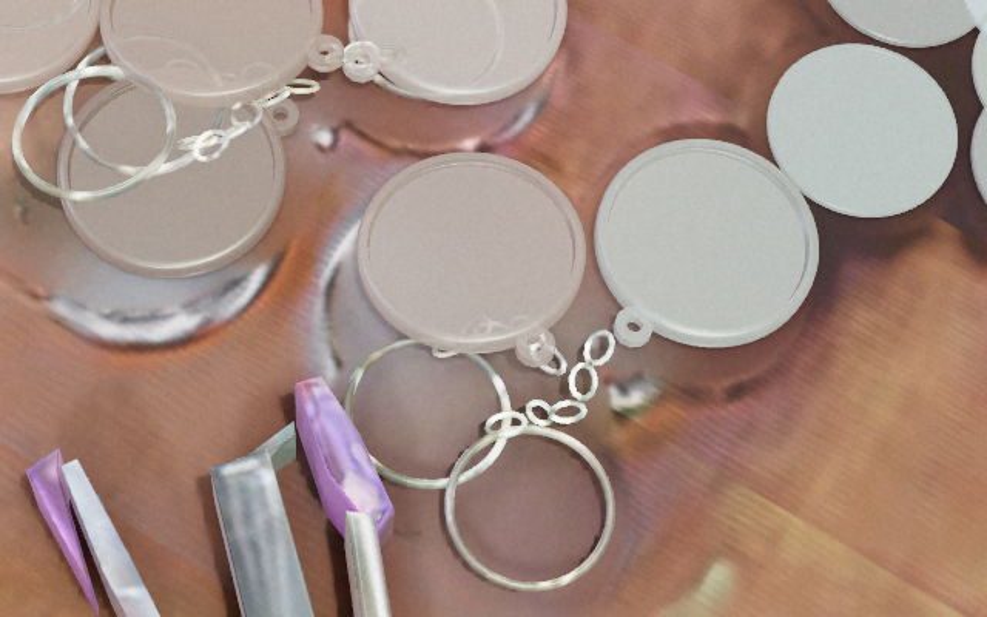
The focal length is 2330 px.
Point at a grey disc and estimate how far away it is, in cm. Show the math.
Pixel: (828, 147)
Edges: (794, 63), (928, 197)
Size in the image = sqrt((928 - 794)^2 + (197 - 63)^2) = 190 px
Actual size: about 3.7 cm
Distance from the camera = focal length * actual size / size in the image = 2330 * 3.7 / 190 = 45.4 cm
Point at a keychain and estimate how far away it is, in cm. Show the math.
Pixel: (486, 221)
Edges: (362, 282), (573, 300)
Size in the image = sqrt((573 - 362)^2 + (300 - 282)^2) = 212 px
Actual size: about 3.8 cm
Distance from the camera = focal length * actual size / size in the image = 2330 * 3.8 / 212 = 41.8 cm
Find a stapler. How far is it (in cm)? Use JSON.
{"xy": [340, 443], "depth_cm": 39.0}
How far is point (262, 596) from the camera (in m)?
0.380
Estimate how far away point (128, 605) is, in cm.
37.6
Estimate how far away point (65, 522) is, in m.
0.383
